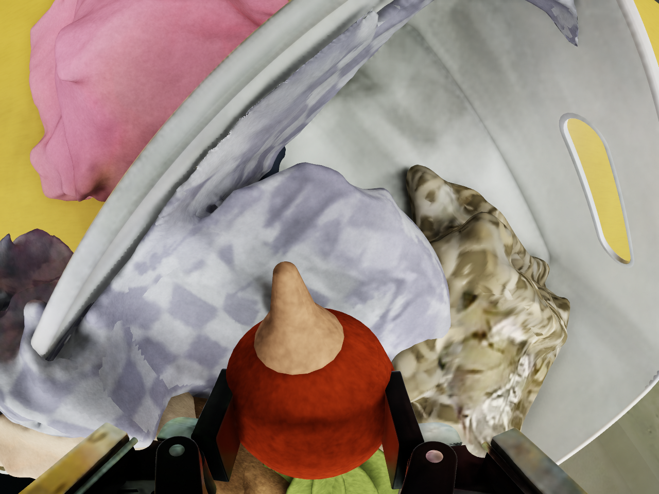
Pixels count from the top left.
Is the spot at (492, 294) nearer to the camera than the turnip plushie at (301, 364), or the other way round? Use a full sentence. Comparing how far the turnip plushie at (301, 364) and the spot at (492, 294) are from the camera, the nearer is the turnip plushie at (301, 364).
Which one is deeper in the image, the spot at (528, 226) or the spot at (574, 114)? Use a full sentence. Comparing how far the spot at (574, 114) and the spot at (528, 226) are from the camera, the farther is the spot at (528, 226).
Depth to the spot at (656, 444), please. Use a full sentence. The range from the camera to the spot at (656, 444) is 211 mm.
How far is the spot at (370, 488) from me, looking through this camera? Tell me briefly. The depth of the spot at (370, 488) is 140 mm.
